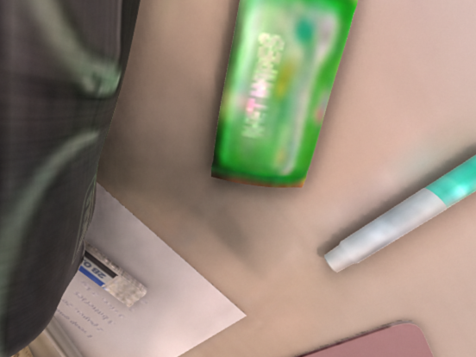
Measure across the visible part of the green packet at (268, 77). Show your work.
Real size ≈ 5.0 cm
Edge pixels: (226, 68), (331, 91)
Apparent size = sqrt((331 - 226)^2 + (91 - 68)^2) = 107 px
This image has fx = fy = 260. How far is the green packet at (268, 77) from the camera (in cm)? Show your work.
Distance = focal length * real size / apparent size = 260 * 5.0 / 107 = 12.1 cm
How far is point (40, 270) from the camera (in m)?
0.091
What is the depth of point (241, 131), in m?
0.122
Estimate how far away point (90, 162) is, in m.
0.103
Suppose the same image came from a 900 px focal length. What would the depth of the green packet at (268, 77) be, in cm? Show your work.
Distance = focal length * real size / apparent size = 900 * 5.0 / 107 = 42.1 cm
